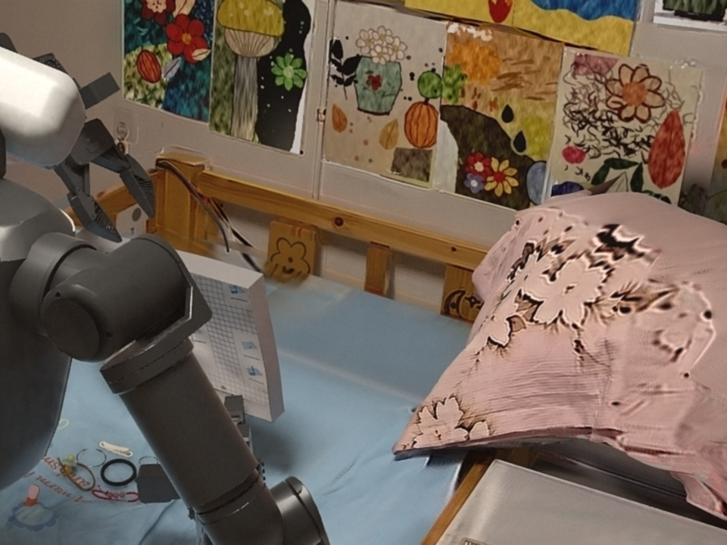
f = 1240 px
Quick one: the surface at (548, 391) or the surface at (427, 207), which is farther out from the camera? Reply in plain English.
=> The surface at (427, 207).
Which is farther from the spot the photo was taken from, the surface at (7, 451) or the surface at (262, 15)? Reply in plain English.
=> The surface at (262, 15), I'd say.
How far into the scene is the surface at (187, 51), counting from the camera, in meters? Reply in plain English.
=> Its depth is about 2.90 m.
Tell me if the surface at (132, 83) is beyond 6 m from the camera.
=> no
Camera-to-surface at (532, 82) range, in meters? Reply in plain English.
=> Roughly 2.54 m.
